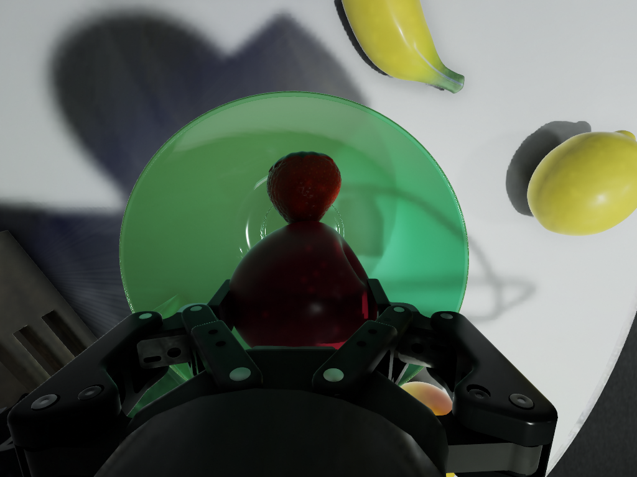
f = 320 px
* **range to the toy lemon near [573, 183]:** 16.8 centimetres
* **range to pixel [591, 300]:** 23.3 centimetres
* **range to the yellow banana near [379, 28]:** 16.1 centimetres
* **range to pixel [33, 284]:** 21.7 centimetres
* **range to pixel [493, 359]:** 10.1 centimetres
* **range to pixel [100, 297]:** 23.3 centimetres
